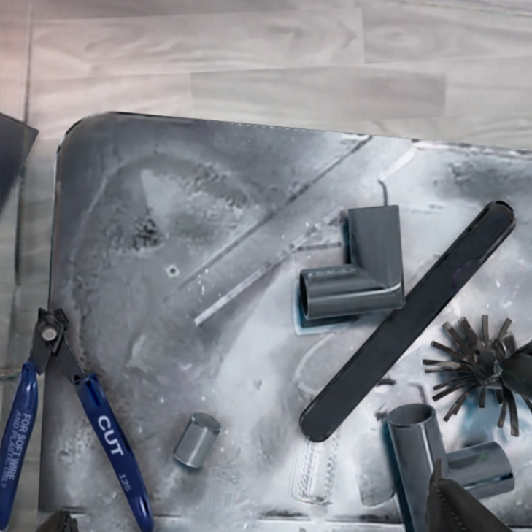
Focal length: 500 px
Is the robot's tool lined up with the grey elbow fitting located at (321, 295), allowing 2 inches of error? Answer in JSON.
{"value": false}
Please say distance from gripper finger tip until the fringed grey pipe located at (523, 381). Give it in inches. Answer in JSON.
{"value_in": 8.0}
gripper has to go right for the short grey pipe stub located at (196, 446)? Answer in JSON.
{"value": false}
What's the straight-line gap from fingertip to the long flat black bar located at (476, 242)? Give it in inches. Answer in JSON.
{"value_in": 9.7}
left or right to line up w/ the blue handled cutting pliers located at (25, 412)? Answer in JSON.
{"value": "left"}
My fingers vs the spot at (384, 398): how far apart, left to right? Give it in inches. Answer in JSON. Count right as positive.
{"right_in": 3.2}
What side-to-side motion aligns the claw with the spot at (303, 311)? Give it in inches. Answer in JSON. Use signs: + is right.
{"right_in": 1.3}
